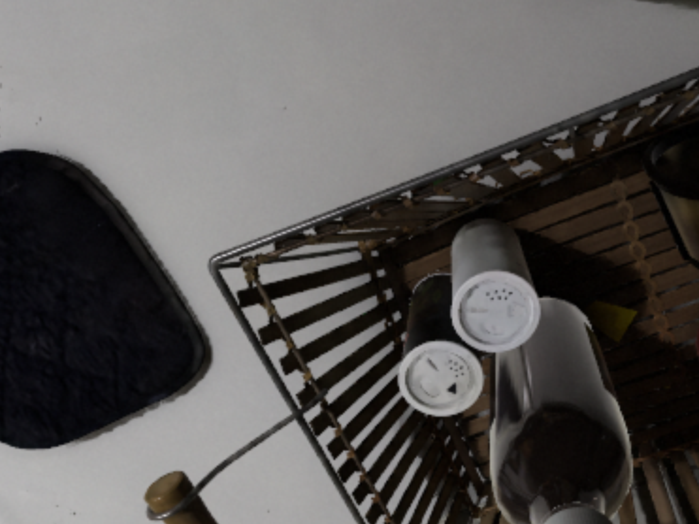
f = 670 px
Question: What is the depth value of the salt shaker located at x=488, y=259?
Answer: 30.6 cm

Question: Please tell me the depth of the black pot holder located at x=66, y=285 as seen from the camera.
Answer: 41.6 cm

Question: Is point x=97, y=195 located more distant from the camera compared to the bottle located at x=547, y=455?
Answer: yes

